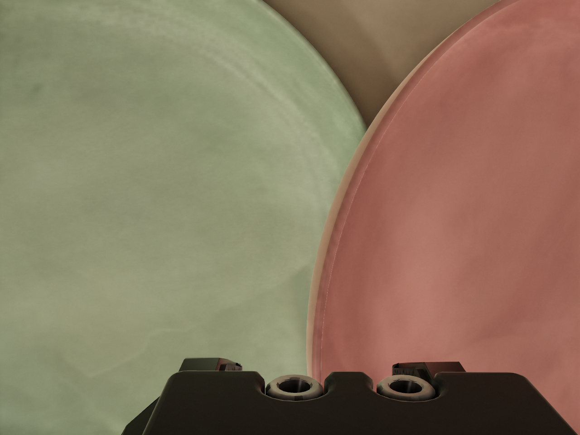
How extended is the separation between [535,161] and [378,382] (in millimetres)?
93

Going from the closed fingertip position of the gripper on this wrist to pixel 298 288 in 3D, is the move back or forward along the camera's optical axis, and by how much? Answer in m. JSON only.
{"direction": "forward", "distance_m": 0.071}

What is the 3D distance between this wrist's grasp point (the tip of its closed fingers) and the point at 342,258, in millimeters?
42

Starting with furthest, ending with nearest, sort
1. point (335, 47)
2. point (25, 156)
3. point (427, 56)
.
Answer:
1. point (335, 47)
2. point (25, 156)
3. point (427, 56)

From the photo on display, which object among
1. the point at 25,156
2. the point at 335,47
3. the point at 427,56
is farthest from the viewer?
the point at 335,47

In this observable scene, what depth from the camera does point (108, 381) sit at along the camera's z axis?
19.8 cm

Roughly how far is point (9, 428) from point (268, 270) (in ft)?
0.320

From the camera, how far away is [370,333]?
182 mm

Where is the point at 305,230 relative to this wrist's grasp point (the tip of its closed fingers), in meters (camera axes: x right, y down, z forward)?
(0.001, -0.031, 0.068)

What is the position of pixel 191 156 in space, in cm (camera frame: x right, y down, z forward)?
(-3.2, -2.0, 19.3)

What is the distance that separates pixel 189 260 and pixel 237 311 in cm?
2.4

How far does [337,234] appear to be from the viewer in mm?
140

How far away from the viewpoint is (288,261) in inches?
8.09

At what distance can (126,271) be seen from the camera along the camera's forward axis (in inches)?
7.65

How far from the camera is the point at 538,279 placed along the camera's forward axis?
217 mm

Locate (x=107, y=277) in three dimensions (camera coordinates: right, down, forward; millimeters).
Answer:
(-59, 20, 193)

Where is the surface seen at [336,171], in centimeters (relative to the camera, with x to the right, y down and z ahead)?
(1.5, -1.5, 19.6)

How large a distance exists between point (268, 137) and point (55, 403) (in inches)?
4.37

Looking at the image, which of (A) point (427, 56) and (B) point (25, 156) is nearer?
(A) point (427, 56)

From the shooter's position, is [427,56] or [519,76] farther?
[519,76]

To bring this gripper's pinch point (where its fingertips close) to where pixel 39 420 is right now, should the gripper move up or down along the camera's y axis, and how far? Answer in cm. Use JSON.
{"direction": "down", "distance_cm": 3.0}

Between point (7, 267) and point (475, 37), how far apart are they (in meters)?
0.156

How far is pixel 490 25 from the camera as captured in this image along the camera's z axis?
16.8 centimetres

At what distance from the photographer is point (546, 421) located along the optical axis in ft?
0.160

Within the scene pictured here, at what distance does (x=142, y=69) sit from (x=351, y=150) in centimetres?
7.0

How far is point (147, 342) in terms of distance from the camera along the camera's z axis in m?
0.199
